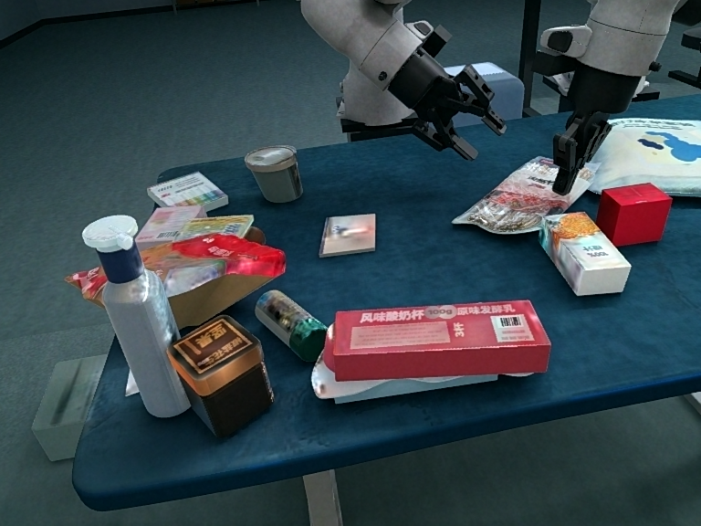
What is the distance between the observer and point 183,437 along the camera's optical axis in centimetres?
49.4

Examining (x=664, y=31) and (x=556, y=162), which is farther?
(x=556, y=162)

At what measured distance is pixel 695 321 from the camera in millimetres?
568

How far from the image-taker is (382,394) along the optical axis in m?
0.512

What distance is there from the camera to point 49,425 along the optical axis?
1.342 m

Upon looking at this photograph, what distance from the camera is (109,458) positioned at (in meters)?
0.481

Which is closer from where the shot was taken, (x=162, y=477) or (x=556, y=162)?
(x=162, y=477)

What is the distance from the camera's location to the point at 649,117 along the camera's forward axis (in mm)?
1059

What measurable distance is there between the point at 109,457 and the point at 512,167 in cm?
73.4

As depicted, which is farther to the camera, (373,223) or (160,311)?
(373,223)

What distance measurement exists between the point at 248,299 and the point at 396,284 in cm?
18.1

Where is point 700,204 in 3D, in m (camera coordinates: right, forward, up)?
(0.495, 0.768, 0.083)

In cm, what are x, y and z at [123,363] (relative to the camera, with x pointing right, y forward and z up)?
(-24.4, 58.3, -10.8)

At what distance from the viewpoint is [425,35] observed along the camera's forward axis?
794 millimetres

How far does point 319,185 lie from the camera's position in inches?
36.11

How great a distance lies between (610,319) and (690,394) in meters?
1.045

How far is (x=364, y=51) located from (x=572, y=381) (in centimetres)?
50.8
